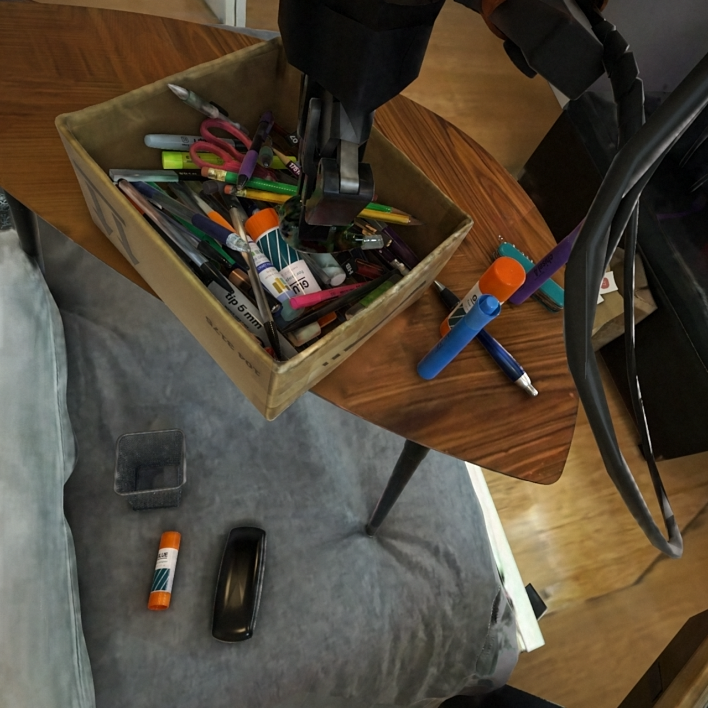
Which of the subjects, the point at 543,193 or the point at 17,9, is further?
the point at 543,193

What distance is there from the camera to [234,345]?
307mm

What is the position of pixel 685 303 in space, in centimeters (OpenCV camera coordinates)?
(94.3, -14.4, 136.8)

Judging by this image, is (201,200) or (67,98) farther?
(67,98)

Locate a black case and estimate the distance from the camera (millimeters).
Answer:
[241,552], 735 millimeters

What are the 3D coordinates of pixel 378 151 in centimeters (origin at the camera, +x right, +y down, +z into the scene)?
(2.0, -16.8, 39.7)

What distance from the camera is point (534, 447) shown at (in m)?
0.425

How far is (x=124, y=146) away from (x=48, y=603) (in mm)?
509

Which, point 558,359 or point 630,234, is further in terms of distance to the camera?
point 558,359

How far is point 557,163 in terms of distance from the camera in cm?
171.0

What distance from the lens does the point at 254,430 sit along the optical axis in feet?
2.818

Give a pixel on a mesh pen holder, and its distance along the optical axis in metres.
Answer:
(147, 490), 0.684 metres

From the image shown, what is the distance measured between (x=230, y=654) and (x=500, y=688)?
20.59 inches

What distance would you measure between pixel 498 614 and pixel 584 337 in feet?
3.096

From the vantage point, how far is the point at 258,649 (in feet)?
2.305

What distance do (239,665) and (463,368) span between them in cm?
56.6

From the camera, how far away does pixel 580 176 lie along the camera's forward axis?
1623 mm

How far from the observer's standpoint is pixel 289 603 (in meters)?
0.741

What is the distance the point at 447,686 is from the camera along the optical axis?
781mm
